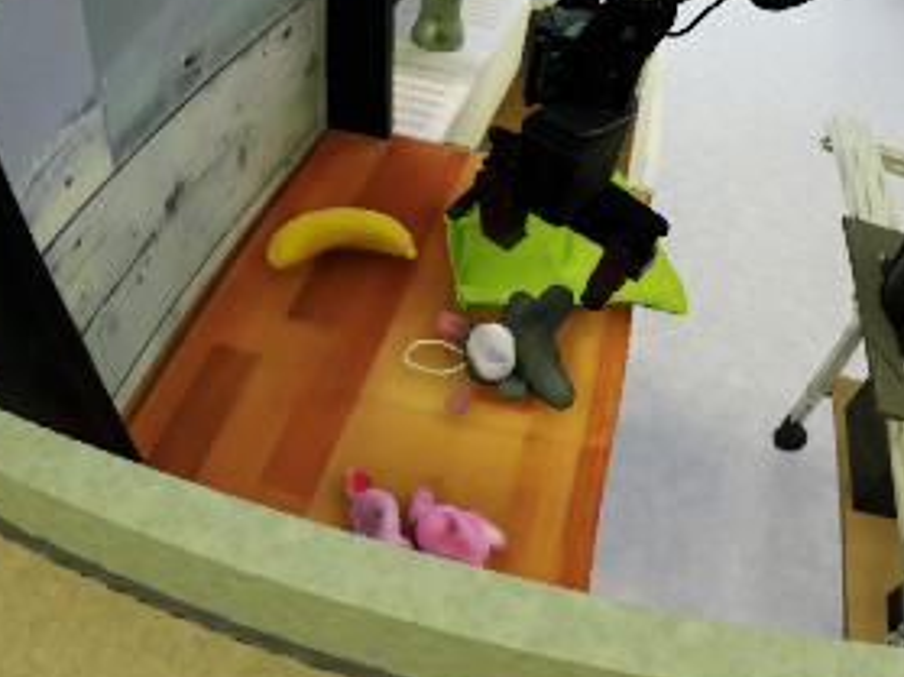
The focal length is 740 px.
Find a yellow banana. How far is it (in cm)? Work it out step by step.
Location: (335, 221)
Edges: (272, 241), (407, 230)
Size in the image = √((407 − 272)² + (241 − 230)²) = 135 px
Actual size ≈ 8.1 cm
Distance from the camera = focal length × actual size / size in the image = 740 × 8.1 / 135 = 44.4 cm
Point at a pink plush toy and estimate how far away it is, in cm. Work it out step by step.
Location: (445, 526)
Edges: (408, 511), (489, 552)
Size in the image = √((489 − 408)² + (552 − 511)²) = 91 px
Actual size ≈ 4.1 cm
Distance from the camera = focal length × actual size / size in the image = 740 × 4.1 / 91 = 33.3 cm
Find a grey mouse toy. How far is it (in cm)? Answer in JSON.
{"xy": [533, 341], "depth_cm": 38.6}
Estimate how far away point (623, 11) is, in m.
0.257
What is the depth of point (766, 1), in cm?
26.4
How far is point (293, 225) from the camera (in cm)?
42.3
